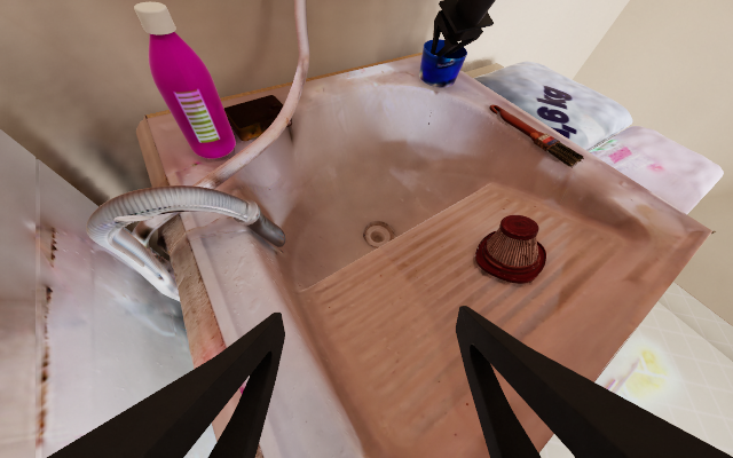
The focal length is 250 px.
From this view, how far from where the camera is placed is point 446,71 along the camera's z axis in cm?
54.1

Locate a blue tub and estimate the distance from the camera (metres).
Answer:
[435,72], 0.547 metres

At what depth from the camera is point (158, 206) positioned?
236mm

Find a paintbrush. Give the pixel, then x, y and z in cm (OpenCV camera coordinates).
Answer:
(564, 150), at (35.8, -14.2, 46.0)

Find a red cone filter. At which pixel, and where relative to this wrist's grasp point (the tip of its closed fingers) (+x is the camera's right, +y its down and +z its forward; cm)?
(505,245), offset (19.6, -1.6, 25.1)

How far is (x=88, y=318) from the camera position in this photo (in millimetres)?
275

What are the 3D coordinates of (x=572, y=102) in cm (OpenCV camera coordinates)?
(48.0, -29.6, 59.2)

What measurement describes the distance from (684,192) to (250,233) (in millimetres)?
758

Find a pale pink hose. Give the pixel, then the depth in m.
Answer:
(245, 157), 0.341 m

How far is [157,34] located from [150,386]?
1.342ft

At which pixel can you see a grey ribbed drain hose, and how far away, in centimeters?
(110, 221), 22.6 centimeters

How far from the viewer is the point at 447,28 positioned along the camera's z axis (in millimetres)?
489

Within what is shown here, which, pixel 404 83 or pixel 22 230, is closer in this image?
pixel 22 230

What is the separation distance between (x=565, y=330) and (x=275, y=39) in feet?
2.066

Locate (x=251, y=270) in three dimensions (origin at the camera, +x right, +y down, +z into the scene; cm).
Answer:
(-13.6, 4.9, 30.0)

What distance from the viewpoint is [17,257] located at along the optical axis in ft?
0.760

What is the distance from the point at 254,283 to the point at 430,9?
2.288 feet

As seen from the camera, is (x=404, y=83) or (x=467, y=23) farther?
(x=404, y=83)

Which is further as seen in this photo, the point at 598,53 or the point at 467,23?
the point at 598,53

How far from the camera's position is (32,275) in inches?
9.33

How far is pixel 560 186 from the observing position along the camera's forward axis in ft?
1.549

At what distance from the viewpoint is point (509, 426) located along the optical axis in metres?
0.080

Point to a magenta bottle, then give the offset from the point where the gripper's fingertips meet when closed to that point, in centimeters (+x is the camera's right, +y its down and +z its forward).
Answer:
[194, 99], offset (-21.6, -20.1, 20.6)
